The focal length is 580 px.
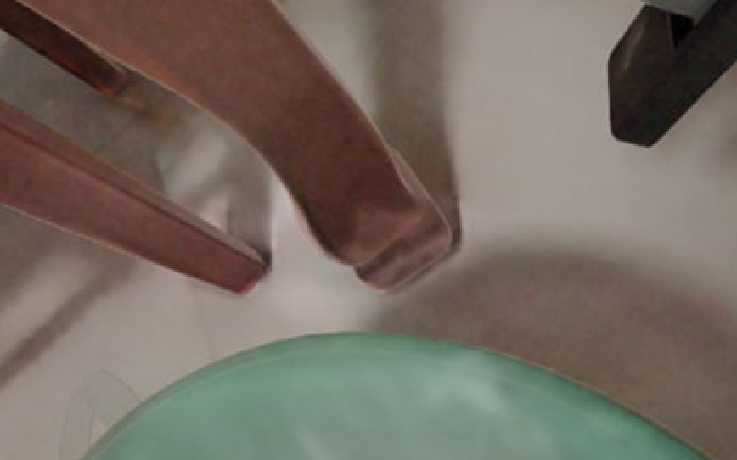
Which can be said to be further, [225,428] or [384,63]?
[384,63]

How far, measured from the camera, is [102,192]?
33.5 centimetres

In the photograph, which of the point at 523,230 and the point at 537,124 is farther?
the point at 537,124

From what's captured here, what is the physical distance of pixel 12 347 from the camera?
583 millimetres

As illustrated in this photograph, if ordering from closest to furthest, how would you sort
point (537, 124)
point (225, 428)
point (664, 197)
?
point (225, 428)
point (664, 197)
point (537, 124)

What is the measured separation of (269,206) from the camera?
50.7 cm

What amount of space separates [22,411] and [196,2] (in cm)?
49.0

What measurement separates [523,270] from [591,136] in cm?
10.6

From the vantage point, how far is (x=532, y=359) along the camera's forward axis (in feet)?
1.187

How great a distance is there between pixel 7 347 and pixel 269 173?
1.073ft

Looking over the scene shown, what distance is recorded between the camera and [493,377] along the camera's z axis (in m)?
0.138

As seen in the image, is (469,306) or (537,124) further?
(537,124)

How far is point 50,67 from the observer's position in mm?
778

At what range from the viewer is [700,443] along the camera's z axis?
1.012 feet

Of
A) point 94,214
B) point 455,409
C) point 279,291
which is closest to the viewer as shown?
point 455,409

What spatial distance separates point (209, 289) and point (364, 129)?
26.2cm

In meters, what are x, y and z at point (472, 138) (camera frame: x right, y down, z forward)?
(0.080, -0.070, 0.443)

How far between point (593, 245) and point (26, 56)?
0.812 m

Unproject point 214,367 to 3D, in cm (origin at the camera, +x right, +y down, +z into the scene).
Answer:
(-4.6, 4.1, 17.5)

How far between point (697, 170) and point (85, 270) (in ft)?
1.764

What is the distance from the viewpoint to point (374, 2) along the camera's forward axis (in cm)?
54.9

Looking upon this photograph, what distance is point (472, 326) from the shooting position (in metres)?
0.386

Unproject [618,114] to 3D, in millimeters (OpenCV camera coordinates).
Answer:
(44, -21, 103)
